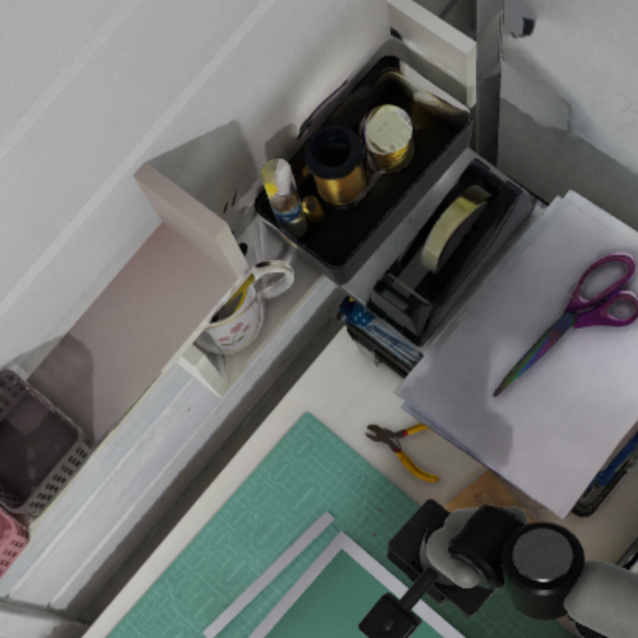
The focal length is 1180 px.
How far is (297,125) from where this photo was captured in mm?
1189

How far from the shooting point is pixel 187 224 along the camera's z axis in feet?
3.268

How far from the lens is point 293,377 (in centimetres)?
169.3

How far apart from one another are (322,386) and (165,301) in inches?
17.79

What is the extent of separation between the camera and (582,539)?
137.2 cm

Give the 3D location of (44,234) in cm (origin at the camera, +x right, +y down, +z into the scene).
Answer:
(-21.7, -6.7, 92.6)

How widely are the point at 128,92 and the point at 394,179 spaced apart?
0.396 meters

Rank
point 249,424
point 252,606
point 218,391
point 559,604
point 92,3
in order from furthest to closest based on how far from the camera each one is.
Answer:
point 249,424 → point 252,606 → point 218,391 → point 559,604 → point 92,3

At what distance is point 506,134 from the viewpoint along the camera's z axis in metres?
1.581

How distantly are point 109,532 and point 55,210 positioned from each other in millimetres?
668

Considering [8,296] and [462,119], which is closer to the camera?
[8,296]

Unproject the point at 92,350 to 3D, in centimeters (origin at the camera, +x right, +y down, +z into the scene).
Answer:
(-20.3, 2.8, 104.6)

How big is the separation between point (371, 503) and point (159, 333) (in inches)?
18.60

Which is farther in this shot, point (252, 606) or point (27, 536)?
point (252, 606)

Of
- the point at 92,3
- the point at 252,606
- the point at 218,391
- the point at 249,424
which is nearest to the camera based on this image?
the point at 92,3

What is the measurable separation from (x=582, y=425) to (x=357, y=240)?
1.016ft

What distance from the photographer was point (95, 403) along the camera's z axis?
103.0 cm

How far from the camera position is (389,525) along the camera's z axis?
1.402 metres

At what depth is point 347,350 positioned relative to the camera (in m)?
1.480

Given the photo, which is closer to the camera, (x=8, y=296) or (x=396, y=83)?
(x=8, y=296)

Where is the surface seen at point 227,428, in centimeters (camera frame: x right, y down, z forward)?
(-12.4, 15.0, 159.6)

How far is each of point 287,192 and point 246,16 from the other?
19.7cm

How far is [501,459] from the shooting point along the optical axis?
1261 mm
